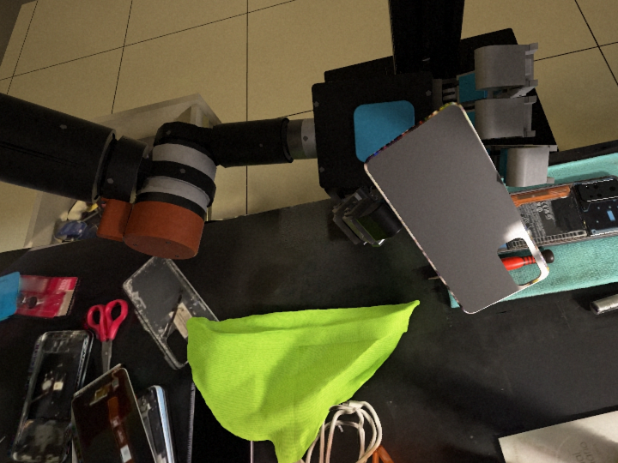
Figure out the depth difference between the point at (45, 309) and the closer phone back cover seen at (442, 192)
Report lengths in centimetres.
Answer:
~30.5 centimetres.
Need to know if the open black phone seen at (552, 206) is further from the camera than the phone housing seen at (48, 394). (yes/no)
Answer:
No.
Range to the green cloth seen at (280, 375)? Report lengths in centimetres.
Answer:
~42.5 centimetres.
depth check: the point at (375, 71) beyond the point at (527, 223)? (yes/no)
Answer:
Yes.
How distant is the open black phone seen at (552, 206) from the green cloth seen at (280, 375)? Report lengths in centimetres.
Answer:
~36.1 centimetres.
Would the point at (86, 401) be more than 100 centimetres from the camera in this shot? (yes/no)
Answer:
No.
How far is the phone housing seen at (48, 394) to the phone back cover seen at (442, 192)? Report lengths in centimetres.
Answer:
~53.8 centimetres.
